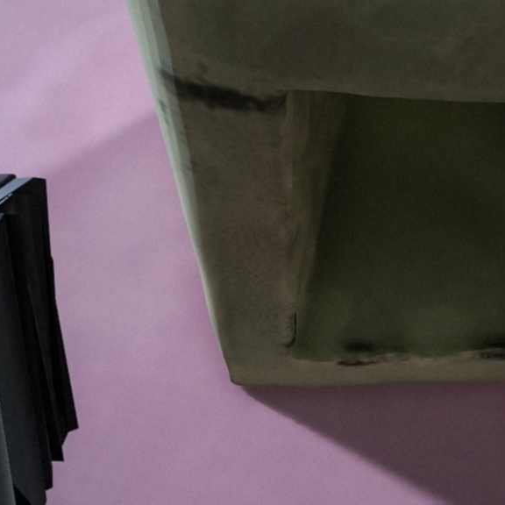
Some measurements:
Pixel (480, 133) is the target. How far do I shift sideways and vertically to align?
[1] right: 3.4 centimeters; up: 0.4 centimeters
[2] left: 3.4 centimeters; up: 0.4 centimeters
1
Pixel (317, 191) is the target. How far do I shift sideways and vertically to align?
right: 0.4 centimeters; up: 0.0 centimeters
What distance is pixel (345, 246) from the robot's fingertips?
[1] 5.3 centimeters
[2] 2.5 centimeters
[3] 3.6 centimeters
1
What's the approach distance from the fingertips to pixel (317, 191)?
[1] 1.3 centimeters
[2] 4.4 centimeters
[3] 2.4 centimeters
2
